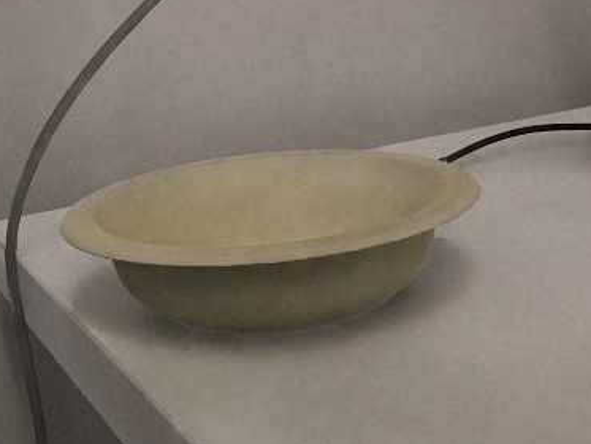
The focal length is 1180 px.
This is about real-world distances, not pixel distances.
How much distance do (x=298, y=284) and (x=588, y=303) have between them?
0.10 meters

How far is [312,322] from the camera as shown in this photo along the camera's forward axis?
41.1 centimetres

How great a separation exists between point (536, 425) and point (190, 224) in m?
0.21

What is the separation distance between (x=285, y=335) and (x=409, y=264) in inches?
2.00

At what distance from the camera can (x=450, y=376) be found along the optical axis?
367 millimetres

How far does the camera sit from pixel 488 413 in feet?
1.12

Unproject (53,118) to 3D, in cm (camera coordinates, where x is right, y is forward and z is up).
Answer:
(-10.9, 52.4, 4.7)

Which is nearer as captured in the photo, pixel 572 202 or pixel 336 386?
pixel 336 386

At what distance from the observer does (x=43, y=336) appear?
0.51 meters

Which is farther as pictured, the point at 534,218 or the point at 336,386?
the point at 534,218

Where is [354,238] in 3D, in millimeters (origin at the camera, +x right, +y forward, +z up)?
(19, 381, -5)

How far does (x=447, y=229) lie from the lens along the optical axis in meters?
0.52

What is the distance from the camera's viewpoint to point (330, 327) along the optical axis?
41.7 centimetres

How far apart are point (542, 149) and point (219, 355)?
0.31 meters

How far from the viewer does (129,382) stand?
0.39m

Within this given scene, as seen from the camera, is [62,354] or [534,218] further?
[534,218]

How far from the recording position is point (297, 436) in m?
0.34
